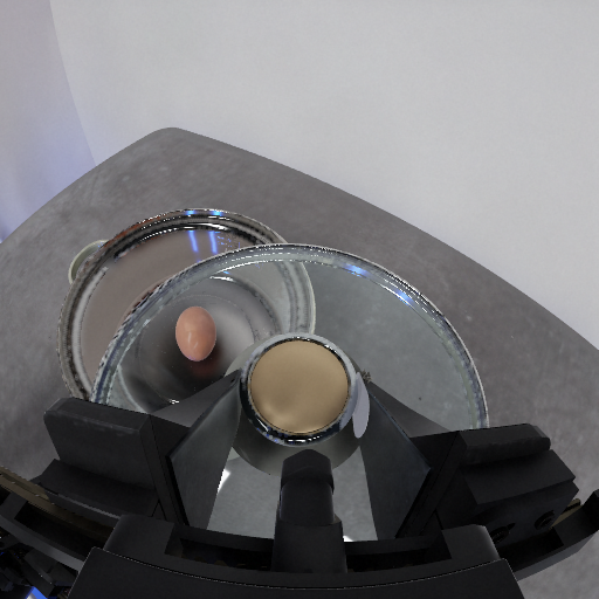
The distance from the camera to the point at (411,211) is 0.505 m.
From the lens, the point at (22,460) is about 0.250 m away.
Of the point at (238,108) and the point at (517,32), the one sitting further away is the point at (238,108).
Between the point at (129,481) and the point at (80,194), the greater distance from the camera belongs to the point at (80,194).
